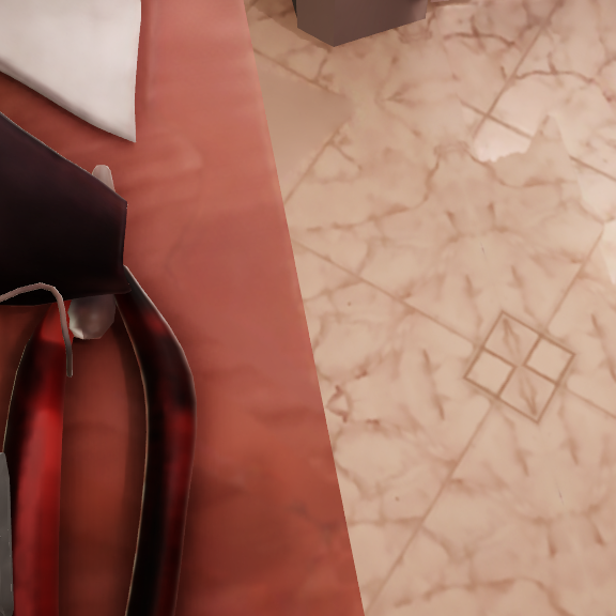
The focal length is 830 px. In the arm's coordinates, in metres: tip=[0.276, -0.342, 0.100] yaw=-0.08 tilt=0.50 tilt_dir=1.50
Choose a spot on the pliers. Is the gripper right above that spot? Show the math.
Pliers: pixel (87, 314)
Where the gripper would land: (324, 569)
Gap right in the image ~ -0.060 m
Gap up in the image ~ 0.061 m
Image right, in the arm's axes = (cos(yaw), sin(yaw)) = (cos(-0.08), sin(-0.08)) = (0.997, -0.080)
Image up, in the arm's axes = (-sin(yaw), cos(yaw)) = (0.080, 0.997)
Move = gap right * image right + gap up * image up = -0.060 * (0.997, -0.080) + 0.061 * (0.080, 0.997) = (-0.055, 0.066) m
New position = tip + move = (0.276, -0.342) + (-0.055, 0.066) = (0.221, -0.276) m
Distance to move = sqrt((-0.055)**2 + 0.066**2) = 0.086 m
Lined up (within 0.02 m)? 0.086 >= 0.02, so no
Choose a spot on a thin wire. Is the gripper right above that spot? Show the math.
Thin wire: pixel (55, 291)
Where the gripper would land: (324, 569)
Gap right in the image ~ -0.061 m
Gap up in the image ~ 0.058 m
Image right, in the arm's axes = (cos(yaw), sin(yaw)) = (cos(-0.08), sin(-0.08)) = (0.997, -0.080)
Image up, in the arm's axes = (-sin(yaw), cos(yaw)) = (0.080, 0.997)
Move = gap right * image right + gap up * image up = -0.061 * (0.997, -0.080) + 0.058 * (0.080, 0.997) = (-0.056, 0.063) m
New position = tip + move = (0.276, -0.342) + (-0.056, 0.063) = (0.220, -0.279) m
Distance to move = sqrt((-0.056)**2 + 0.063**2) = 0.084 m
Lined up (within 0.02 m)? 0.084 >= 0.02, so no
